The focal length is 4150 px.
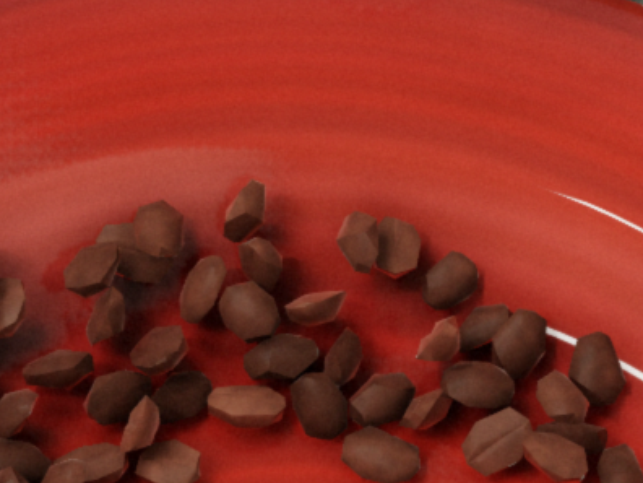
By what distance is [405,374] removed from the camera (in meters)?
0.601

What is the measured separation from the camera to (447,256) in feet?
1.997

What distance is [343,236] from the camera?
60.2cm

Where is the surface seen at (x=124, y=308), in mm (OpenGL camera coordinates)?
(-28, -10, -596)

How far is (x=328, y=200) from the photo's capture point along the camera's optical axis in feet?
2.008

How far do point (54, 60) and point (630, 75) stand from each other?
85 millimetres

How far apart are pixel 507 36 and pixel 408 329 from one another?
0.150 feet

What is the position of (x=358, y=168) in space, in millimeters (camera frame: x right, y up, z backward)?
(5, 11, -612)

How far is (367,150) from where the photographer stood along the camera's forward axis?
0.611m

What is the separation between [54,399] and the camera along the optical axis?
0.602 meters

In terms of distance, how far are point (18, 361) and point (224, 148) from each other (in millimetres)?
44

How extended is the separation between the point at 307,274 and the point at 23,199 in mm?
43

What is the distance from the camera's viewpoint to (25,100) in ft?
1.999

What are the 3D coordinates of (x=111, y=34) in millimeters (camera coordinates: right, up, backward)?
(-31, 30, -613)

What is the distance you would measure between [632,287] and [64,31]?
0.092 metres

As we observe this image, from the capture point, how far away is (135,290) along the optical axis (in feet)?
2.002

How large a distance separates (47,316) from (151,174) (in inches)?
1.01

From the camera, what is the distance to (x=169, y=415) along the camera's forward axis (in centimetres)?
59.8
